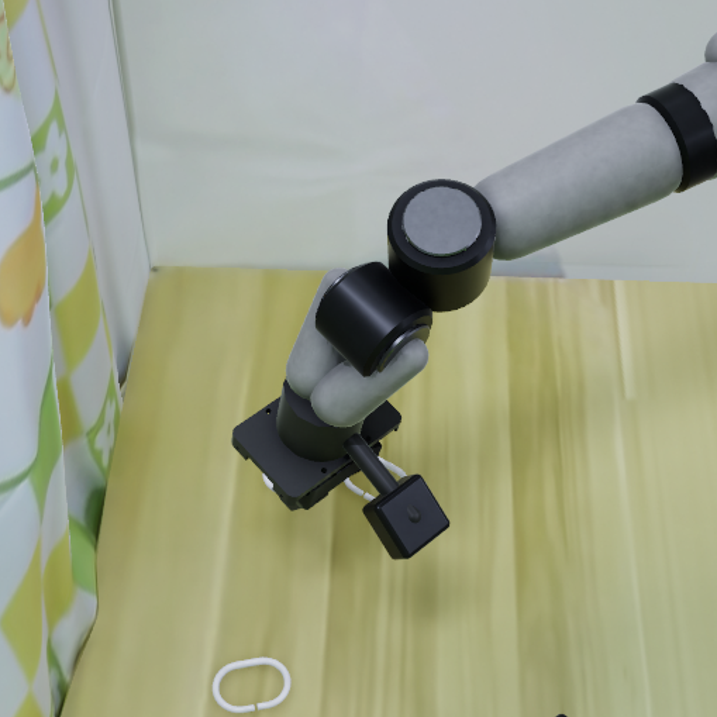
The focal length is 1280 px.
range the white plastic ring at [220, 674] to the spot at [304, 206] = 44.1 centimetres
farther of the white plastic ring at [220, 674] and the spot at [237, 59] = the spot at [237, 59]
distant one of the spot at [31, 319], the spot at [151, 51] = the spot at [151, 51]
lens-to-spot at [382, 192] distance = 112.1 centimetres
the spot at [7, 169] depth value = 62.0 centimetres
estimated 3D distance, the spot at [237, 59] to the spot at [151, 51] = 6.8 centimetres
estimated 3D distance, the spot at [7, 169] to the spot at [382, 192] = 53.9 centimetres
